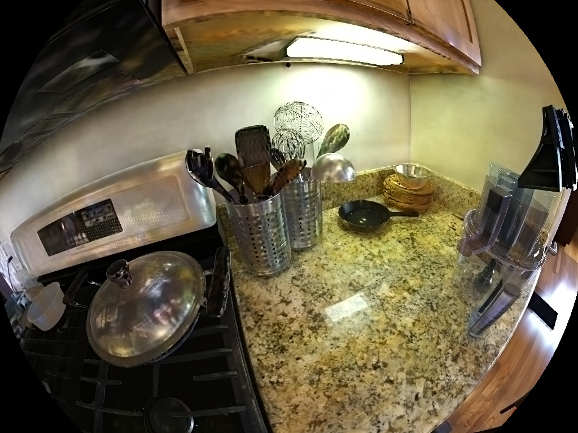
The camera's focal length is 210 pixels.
- What is the depth value of the spot at pixel (414, 218)?
- Roughly 57.1 centimeters from the viewpoint.
- Depth to the steel utensil holder at pixel (272, 261), please.
- The camera is 42.7 centimeters from the steel utensil holder at pixel (272, 261).
- Give me the direct distance from the clear food processor lid at pixel (519, 226) to the pan lid at pixel (119, 326).
- I'd say 60.2 centimeters.
- How far off is the spatula at pixel (262, 175) from whoever took this picture?
- The spatula at pixel (262, 175) sits about 39.7 centimeters away.
- Checking: how far is the stove grate at pixel (240, 377) from my camera right now?
- The depth is 22.9 centimeters.
- What depth would a depth sensor at the camera report for the spot at pixel (106, 359)?
- Estimated at 16.1 centimeters.
- Where along the depth axis is the clear food processor jar at pixel (486, 285), counting from the camera?
- Roughly 22.4 centimeters.
- Which lies at a shorter distance from the camera: the pan lid at pixel (119, 326) or the food pusher at pixel (508, 185)?
- The food pusher is the nearer one.
